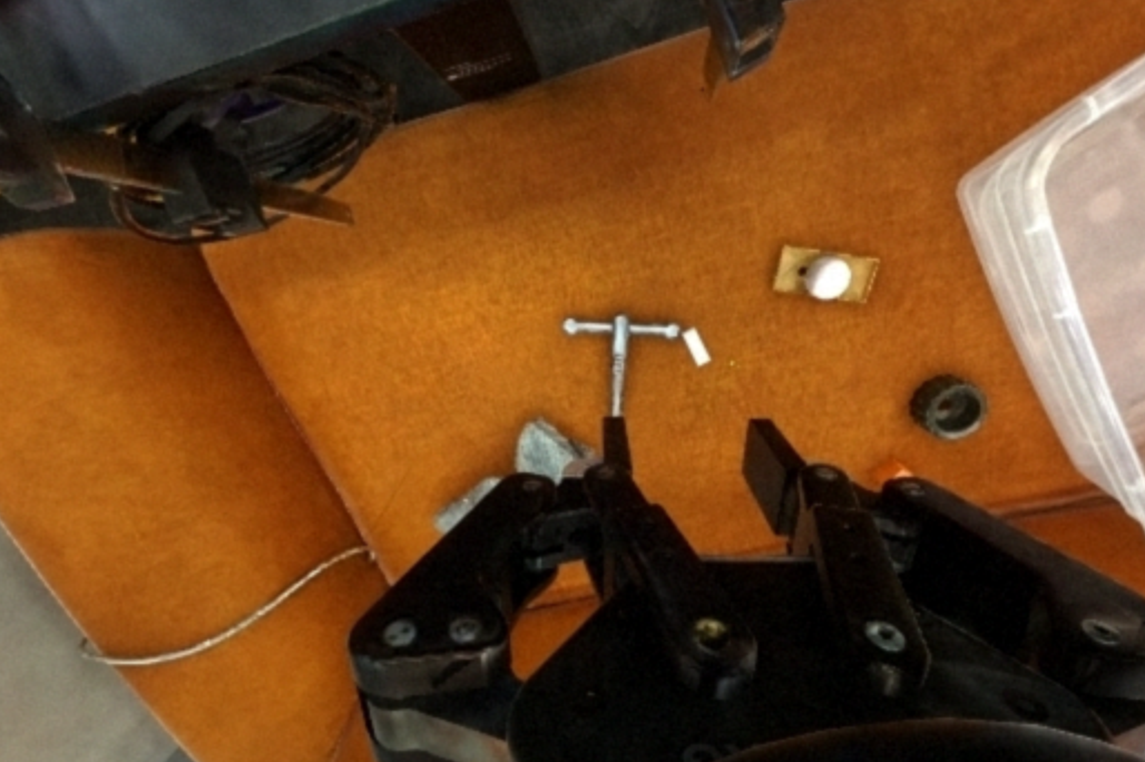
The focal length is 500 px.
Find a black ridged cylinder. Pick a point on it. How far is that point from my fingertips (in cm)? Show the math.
Where the fingertips would meet: at (683, 444), depth ≈ 17.3 cm
Black ridged cylinder: at (956, 415), depth ≈ 50.4 cm
Forward = object depth - fingertip depth = 50.4 - 17.3 = 33.1 cm
Right of the fingertips ≈ 32.9 cm
Down from the fingertips ≈ -0.9 cm
Distance = sqrt(forward^2 + right^2 + down^2) = sqrt(33.1^2 + 32.9^2 + (-0.9)^2) = 46.7 cm
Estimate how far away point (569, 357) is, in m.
0.512
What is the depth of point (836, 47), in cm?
43.3
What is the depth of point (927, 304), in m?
0.478
